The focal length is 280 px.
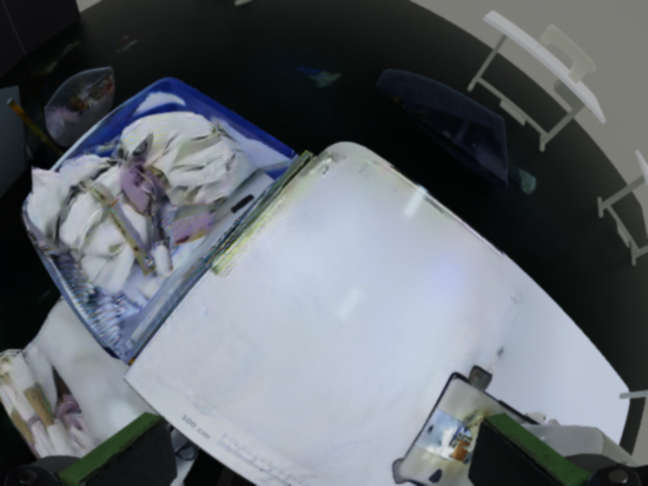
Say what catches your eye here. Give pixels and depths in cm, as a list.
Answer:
- fabric bundles [28, 369]: 35.3 cm
- flat rectangular plate [427, 439]: 33.4 cm

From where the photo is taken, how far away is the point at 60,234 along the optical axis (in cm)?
36.2

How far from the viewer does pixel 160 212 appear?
502mm

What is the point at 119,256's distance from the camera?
41.2 centimetres

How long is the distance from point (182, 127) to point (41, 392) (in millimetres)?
700

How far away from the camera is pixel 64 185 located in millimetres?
378

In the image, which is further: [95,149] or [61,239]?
[95,149]

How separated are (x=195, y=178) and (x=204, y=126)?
0.108 meters

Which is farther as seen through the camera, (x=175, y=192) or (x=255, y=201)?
(x=175, y=192)

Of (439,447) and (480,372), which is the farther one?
(480,372)

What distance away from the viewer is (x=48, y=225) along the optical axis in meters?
0.346

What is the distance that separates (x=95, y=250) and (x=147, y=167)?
182mm

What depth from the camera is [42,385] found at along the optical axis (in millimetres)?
362

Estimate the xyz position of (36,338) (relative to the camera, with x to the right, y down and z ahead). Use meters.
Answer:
(-0.747, 0.249, 0.433)

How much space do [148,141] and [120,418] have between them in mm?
583

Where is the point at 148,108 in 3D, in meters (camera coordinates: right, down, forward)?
(-0.410, -0.313, 0.521)

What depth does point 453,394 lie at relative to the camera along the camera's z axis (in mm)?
368

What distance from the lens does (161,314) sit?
34.6 centimetres
